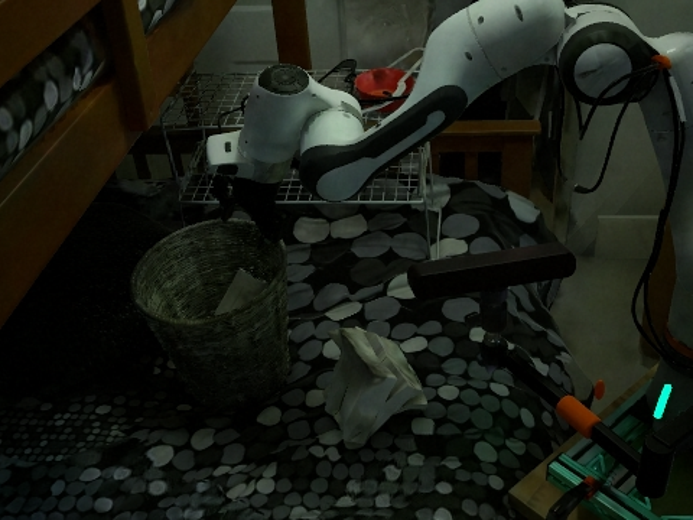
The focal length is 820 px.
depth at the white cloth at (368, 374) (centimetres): 131
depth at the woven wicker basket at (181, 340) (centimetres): 138
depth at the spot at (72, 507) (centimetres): 132
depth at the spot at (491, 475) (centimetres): 136
